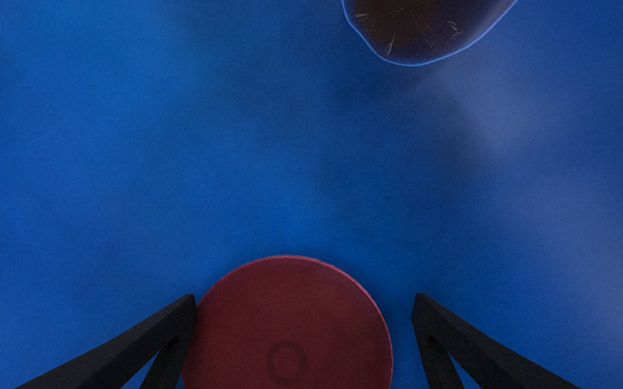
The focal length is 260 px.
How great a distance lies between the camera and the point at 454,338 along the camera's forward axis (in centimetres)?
7.6

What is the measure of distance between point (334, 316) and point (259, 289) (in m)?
0.033

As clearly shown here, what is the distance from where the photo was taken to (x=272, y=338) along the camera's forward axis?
0.108m

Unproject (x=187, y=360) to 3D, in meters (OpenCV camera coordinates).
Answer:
(-0.052, 0.071, 0.108)

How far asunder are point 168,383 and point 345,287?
7.0 cm

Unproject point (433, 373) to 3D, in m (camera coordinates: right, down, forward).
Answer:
(0.041, 0.062, 0.088)

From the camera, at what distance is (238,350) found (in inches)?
4.26

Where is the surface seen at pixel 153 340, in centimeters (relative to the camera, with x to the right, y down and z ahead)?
(-4.8, 4.5, 7.8)

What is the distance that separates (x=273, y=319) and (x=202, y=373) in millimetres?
37

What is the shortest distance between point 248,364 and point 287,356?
17mm

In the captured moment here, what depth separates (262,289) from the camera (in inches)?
4.27

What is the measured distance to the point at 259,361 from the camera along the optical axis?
108mm

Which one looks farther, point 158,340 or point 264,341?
point 264,341

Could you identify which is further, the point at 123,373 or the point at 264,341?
the point at 264,341

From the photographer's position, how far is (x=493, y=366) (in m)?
0.061

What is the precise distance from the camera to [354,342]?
108mm

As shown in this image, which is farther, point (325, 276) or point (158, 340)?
point (325, 276)

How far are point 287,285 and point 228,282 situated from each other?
0.081 ft

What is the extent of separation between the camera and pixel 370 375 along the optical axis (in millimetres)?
108

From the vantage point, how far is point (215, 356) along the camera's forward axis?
0.108 metres
